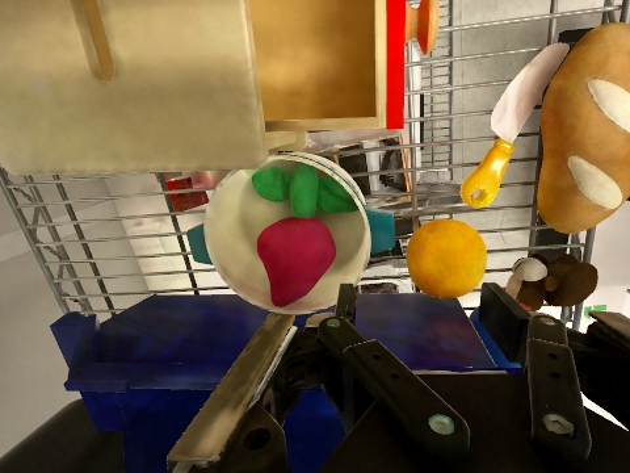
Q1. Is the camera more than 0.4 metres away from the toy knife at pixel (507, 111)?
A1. No

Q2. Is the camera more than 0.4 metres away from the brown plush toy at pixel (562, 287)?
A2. No

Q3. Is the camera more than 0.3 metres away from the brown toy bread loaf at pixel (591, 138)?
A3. No

